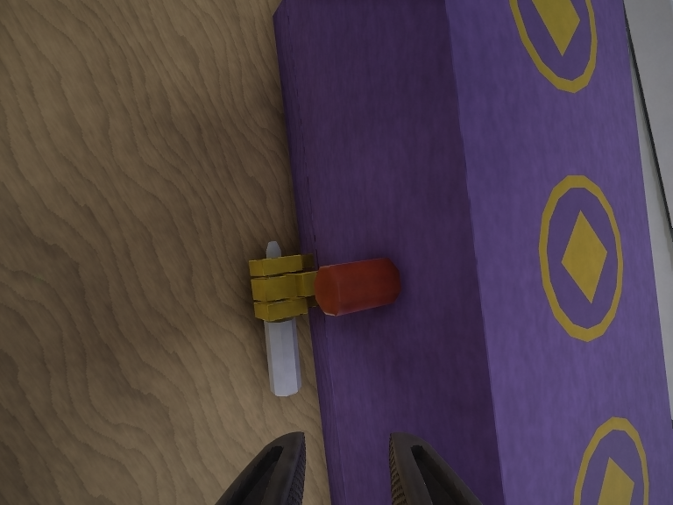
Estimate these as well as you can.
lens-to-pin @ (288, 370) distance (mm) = 146
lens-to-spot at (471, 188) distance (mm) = 91
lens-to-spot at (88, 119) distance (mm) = 133
